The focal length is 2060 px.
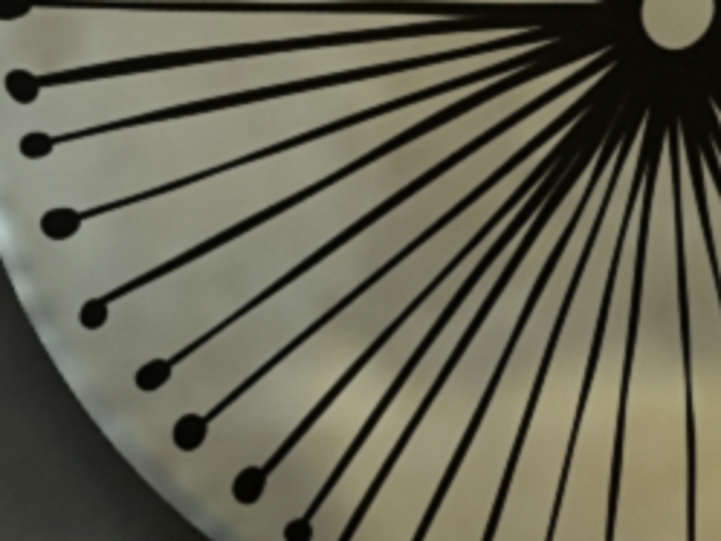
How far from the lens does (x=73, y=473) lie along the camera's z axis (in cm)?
16.1

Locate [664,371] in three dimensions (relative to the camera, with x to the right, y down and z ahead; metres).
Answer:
(0.023, 0.008, 0.153)

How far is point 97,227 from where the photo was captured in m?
0.148

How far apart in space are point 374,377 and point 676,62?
0.104 feet

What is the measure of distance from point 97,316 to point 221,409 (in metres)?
0.011

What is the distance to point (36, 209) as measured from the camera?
14.8 cm

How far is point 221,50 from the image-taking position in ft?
0.479

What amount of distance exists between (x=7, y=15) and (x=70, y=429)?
3.4cm

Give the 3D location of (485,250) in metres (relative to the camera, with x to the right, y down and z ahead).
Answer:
(0.009, -0.001, 0.150)

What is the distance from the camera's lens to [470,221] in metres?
0.150

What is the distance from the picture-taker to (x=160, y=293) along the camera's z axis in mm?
150

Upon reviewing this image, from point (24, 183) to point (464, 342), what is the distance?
0.034 meters

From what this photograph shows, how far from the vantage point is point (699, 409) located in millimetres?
154

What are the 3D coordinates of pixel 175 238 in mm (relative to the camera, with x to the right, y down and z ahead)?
(-13, -2, 149)

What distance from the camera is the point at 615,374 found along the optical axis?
0.503ft

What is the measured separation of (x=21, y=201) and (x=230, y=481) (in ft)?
0.085

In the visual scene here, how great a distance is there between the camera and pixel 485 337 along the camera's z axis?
15.2cm
